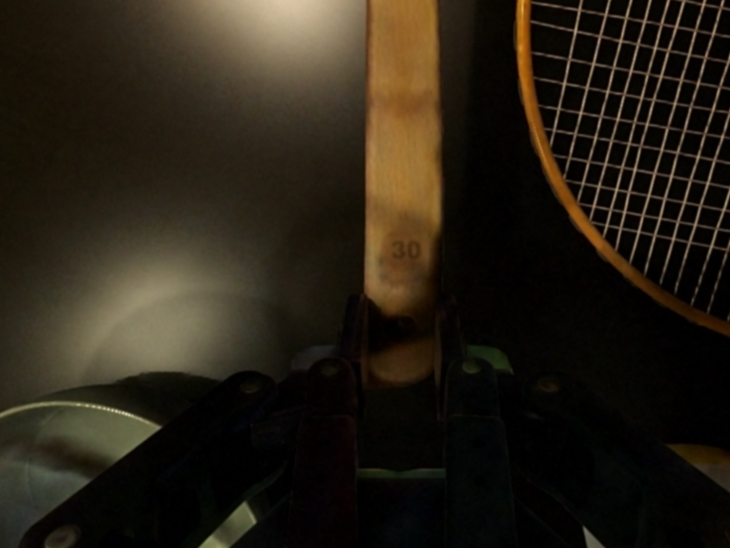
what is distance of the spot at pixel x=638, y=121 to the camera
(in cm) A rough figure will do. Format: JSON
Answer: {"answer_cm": 24}
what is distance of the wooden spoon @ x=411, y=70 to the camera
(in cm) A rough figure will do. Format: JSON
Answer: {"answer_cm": 15}
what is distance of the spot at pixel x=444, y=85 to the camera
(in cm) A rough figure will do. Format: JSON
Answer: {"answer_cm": 25}
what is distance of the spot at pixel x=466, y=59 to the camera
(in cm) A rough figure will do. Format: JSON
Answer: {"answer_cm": 24}
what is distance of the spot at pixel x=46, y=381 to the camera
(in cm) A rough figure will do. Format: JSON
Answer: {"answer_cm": 33}
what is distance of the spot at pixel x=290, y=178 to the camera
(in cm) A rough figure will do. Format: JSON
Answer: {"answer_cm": 27}
